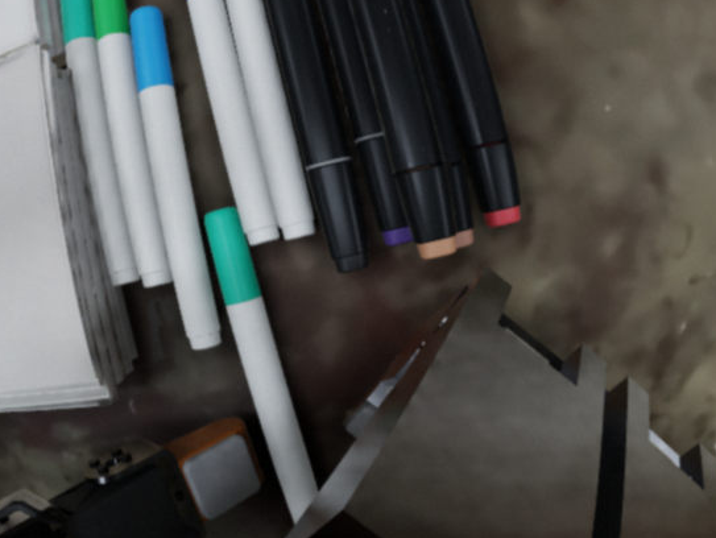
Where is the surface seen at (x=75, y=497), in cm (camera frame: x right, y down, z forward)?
(-8.4, 7.0, 14.2)

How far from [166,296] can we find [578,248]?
15.2cm

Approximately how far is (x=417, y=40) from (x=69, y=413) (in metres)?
0.19

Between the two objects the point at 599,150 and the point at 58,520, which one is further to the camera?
the point at 599,150

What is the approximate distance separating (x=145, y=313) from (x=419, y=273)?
0.331 ft

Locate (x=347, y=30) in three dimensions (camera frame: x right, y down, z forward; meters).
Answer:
(-0.003, -0.078, 0.170)

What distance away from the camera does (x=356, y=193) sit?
17.6 cm

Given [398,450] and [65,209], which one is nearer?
[398,450]

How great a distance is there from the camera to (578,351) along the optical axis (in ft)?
0.33

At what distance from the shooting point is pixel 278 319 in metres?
0.19

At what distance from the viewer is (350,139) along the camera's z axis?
0.19 metres

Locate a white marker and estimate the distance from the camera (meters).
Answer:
[273, 390], 0.184 meters

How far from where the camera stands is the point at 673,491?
81mm

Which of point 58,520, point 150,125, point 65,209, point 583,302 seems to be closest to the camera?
point 58,520

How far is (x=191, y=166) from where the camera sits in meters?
0.19

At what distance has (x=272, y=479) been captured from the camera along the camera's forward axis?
0.652 ft

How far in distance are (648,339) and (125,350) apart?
0.648 feet

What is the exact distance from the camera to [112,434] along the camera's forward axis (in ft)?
0.64
